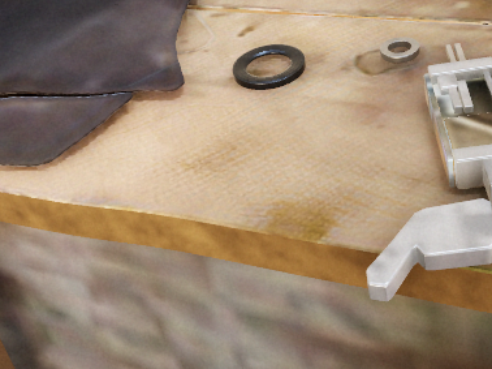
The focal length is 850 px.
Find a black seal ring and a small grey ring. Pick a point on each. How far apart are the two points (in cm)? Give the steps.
Black seal ring: pixel (296, 71), depth: about 34.3 cm
Small grey ring: pixel (385, 47), depth: about 34.4 cm
Offset across the image: about 3.8 cm
Depth offset = 34.4 - 34.3 = 0.1 cm
Total distance = sqrt(offset across the image^2 + depth offset^2) = sqrt(3.8^2 + 0.1^2) = 3.8 cm
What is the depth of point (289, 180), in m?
0.293
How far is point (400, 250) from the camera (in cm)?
24.5
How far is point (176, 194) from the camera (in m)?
0.298
